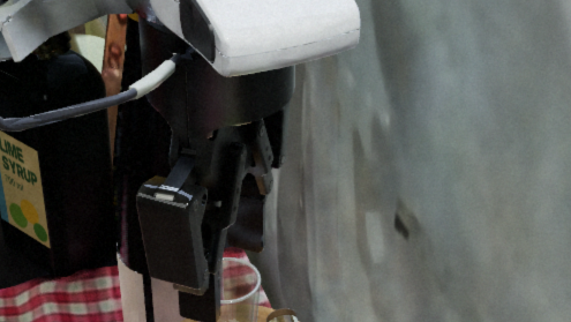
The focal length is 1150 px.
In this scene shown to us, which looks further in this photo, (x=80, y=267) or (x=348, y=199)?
(x=80, y=267)

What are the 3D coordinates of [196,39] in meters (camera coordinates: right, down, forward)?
(-0.037, -0.051, 0.482)

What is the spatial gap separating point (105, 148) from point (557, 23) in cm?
51.8

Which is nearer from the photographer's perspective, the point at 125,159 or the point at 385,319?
the point at 385,319

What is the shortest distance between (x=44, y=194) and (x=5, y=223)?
0.080m

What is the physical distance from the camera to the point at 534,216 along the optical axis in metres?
0.444

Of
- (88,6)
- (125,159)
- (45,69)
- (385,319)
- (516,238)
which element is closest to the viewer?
(516,238)

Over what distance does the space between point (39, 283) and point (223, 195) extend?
0.356m

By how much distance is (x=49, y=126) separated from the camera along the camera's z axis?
0.807m

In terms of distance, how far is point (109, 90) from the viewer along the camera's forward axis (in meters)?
0.941

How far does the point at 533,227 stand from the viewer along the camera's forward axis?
1.466ft

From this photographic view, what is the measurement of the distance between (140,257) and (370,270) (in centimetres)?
18.5

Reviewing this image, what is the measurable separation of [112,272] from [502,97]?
0.509 meters

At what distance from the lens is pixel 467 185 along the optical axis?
499 millimetres

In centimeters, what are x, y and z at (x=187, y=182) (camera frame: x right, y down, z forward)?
(-4.7, 1.0, 54.3)

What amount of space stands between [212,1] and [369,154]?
0.175m

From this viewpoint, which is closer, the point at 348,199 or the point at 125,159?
the point at 348,199

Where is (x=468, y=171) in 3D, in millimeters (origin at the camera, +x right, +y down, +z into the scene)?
(79, 4, 495)

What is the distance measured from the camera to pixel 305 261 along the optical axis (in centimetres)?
77.3

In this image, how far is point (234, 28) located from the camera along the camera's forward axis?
45.9cm

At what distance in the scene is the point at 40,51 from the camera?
0.545 m

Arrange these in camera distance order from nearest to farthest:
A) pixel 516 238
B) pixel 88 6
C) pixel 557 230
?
pixel 557 230
pixel 516 238
pixel 88 6

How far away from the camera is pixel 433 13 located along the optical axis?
503mm
